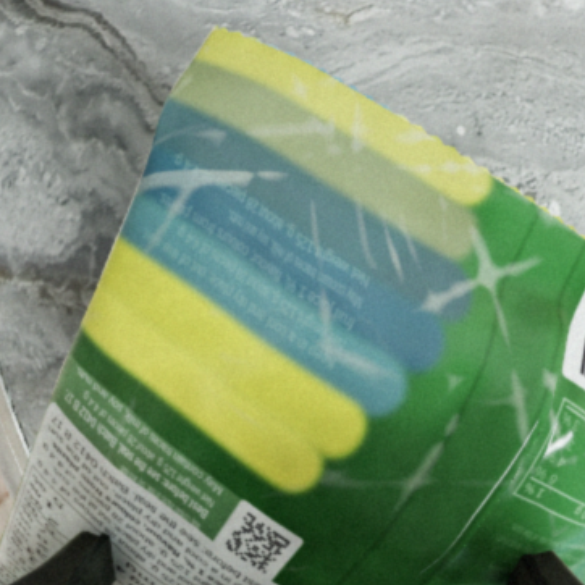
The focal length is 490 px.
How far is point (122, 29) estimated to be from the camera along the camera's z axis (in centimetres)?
16.1

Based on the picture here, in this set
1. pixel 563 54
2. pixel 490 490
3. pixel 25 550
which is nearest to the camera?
pixel 490 490

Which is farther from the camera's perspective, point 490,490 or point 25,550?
point 25,550

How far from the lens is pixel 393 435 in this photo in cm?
6.6

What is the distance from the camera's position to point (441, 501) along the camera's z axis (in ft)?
0.210

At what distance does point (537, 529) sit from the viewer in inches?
2.61

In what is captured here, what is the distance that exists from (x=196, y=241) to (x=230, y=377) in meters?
0.020

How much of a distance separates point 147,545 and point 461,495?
0.169 feet

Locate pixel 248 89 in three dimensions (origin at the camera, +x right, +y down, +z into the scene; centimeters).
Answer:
(-0.7, -3.1, 6.9)

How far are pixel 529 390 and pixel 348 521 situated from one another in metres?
0.032

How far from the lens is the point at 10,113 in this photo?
6.65 inches

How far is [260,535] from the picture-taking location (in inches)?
2.67

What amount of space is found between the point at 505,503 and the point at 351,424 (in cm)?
2.8

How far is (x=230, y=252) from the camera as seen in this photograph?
2.70 inches

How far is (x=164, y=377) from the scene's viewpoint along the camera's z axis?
6.9 centimetres

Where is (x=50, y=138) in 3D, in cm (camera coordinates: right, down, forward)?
(-9.5, -6.0, 16.8)

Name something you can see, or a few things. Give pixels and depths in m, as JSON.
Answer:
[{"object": "green snack bag", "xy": [416, 346], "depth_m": 0.065}]

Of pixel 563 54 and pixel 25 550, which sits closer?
pixel 25 550
